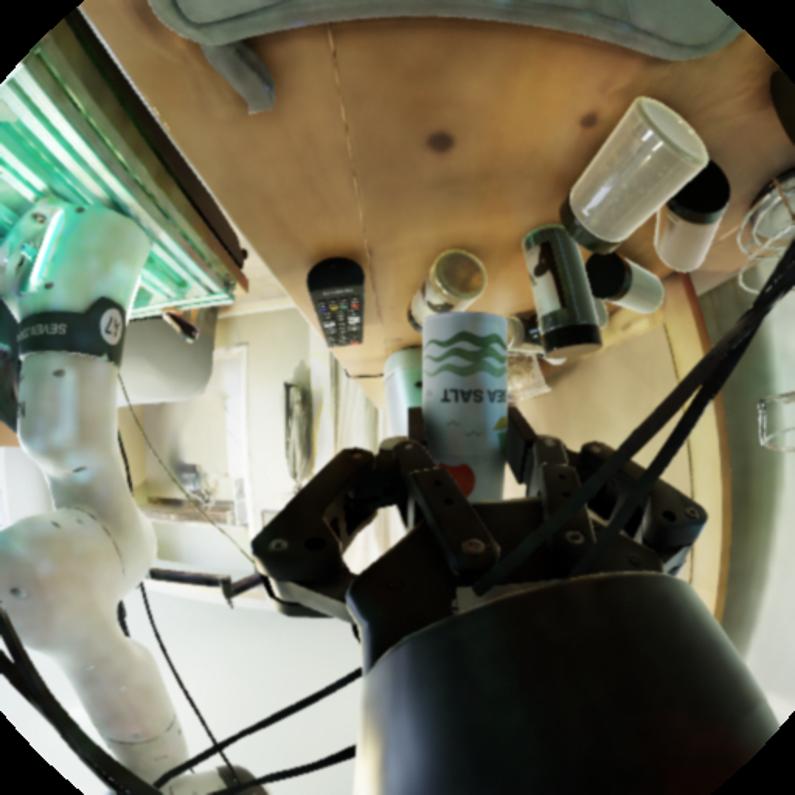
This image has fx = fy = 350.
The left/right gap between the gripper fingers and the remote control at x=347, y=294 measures 3 inches left.
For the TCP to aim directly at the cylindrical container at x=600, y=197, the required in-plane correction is 3 inches right and 5 inches up.
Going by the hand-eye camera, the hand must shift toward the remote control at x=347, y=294 up.
